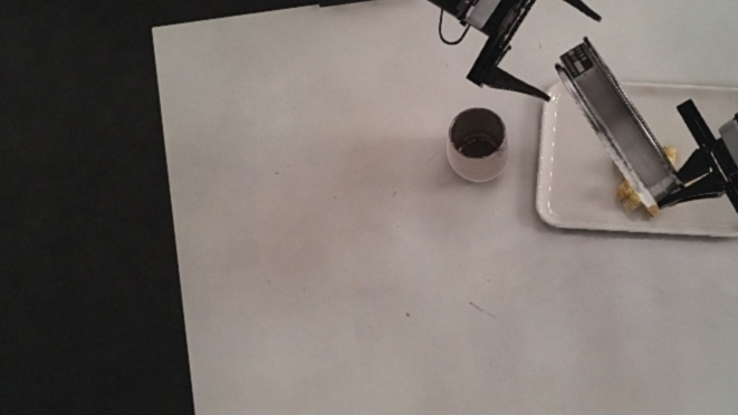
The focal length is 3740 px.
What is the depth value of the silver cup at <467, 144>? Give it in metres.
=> I'd say 4.43 m.
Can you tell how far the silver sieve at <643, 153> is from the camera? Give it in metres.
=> Roughly 4.11 m from the viewpoint.
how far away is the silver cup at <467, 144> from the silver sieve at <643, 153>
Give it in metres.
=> Just about 0.37 m.
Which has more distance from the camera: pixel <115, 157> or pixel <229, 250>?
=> Pixel <115, 157> is the more distant one.
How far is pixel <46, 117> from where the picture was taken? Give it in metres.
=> 5.33 m.
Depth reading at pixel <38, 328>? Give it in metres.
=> About 5.20 m from the camera.
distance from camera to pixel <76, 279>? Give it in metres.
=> Around 5.22 m.
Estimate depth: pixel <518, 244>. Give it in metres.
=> It's about 4.39 m away.
